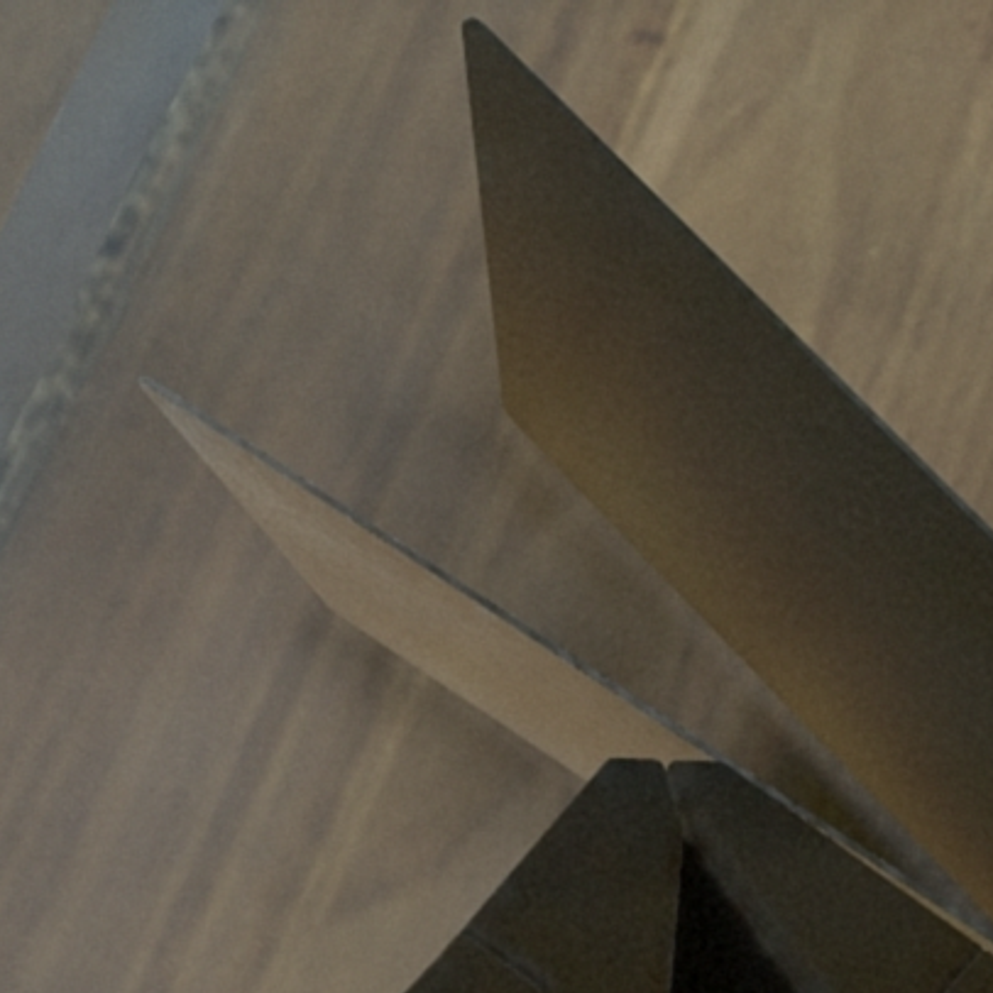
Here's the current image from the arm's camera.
sideways move to point (x=544, y=546)	0.3 inches to the left
point (x=544, y=546) camera range	9.2 inches
